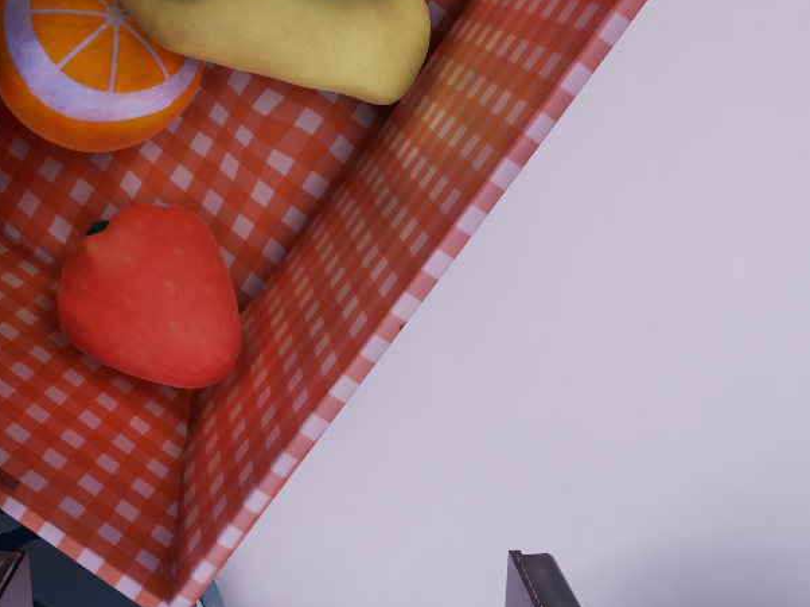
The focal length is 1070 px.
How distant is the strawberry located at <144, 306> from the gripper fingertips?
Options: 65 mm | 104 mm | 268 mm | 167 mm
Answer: 104 mm
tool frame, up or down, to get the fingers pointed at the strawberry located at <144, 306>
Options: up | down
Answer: up
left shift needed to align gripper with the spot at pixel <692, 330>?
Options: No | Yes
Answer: No
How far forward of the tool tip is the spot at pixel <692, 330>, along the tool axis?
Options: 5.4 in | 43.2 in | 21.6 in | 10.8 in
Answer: 5.4 in
